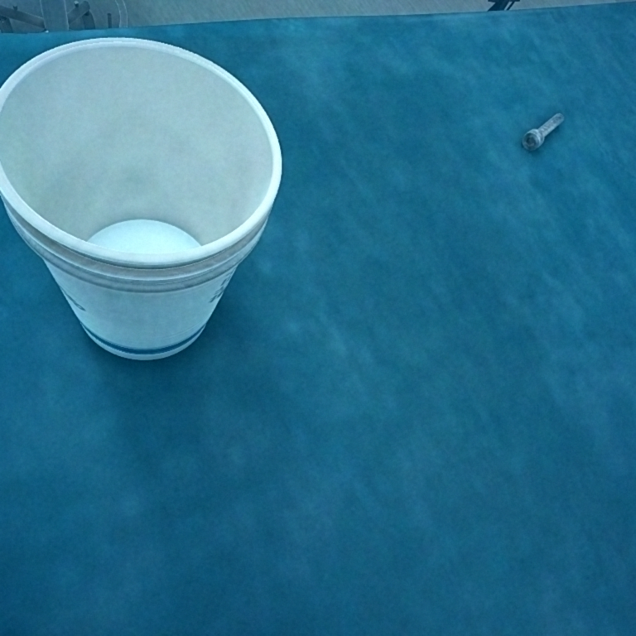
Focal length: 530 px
<question>Distance of point x=548, y=272 relative to the silver metal bolt seen at x=530, y=138 in inches? Just the number.</question>
<answer>3.7</answer>
<question>How far is point x=436, y=182 from where the picture was taken in inches? Just the number.</question>
<answer>11.7</answer>
<question>From where this photo was taken, how far away is the silver metal bolt seen at x=530, y=138 in inches? Just the number.</question>
<answer>13.0</answer>
<question>If you measured straight from point x=452, y=380 to point x=156, y=171 with a ruler, what would you get in inches? Just the number.</question>
<answer>6.2</answer>
<question>the camera and point x=321, y=621 more than 4 inches apart? Return a boolean.</question>
<answer>True</answer>
<question>Which is more close to camera, point x=156, y=171 or point x=452, y=380?</question>
<answer>point x=156, y=171</answer>
<question>Straight-line distance, point x=321, y=621 to point x=541, y=348 in inches? Just the number.</question>
<answer>6.5</answer>
